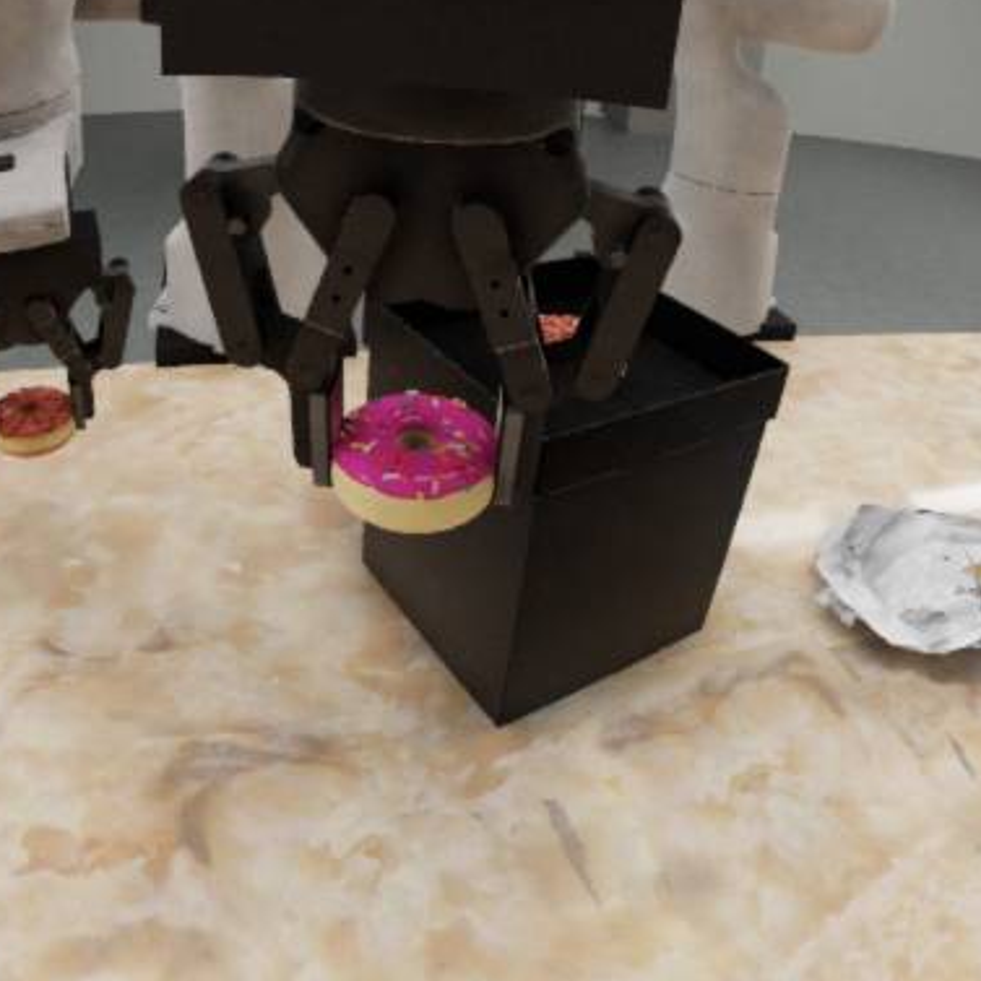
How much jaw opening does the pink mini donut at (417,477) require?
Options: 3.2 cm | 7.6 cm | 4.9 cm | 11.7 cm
4.9 cm
